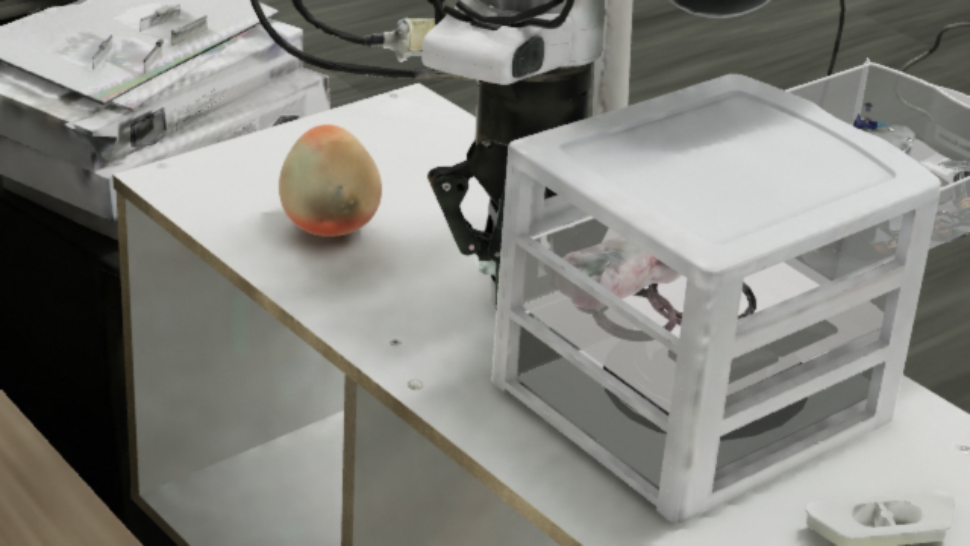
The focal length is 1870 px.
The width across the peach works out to 0.08 meters.
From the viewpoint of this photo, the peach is 1.32 meters away.
